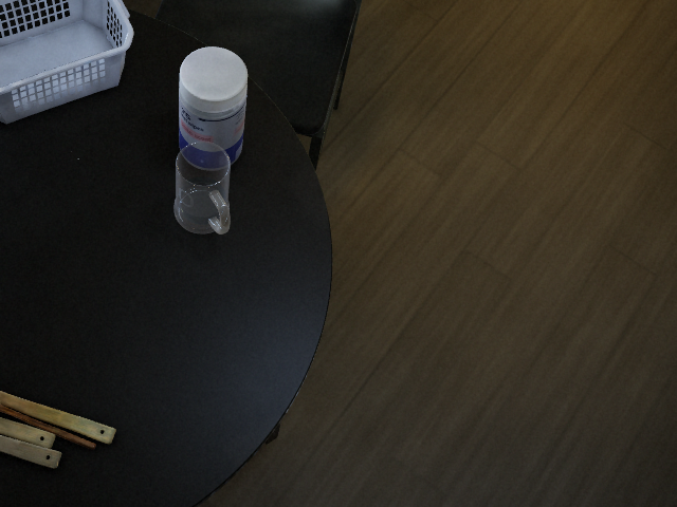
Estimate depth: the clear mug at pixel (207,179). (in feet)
5.6

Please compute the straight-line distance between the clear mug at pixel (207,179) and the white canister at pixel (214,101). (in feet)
0.6

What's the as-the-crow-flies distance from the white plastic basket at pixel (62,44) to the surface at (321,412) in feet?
3.4

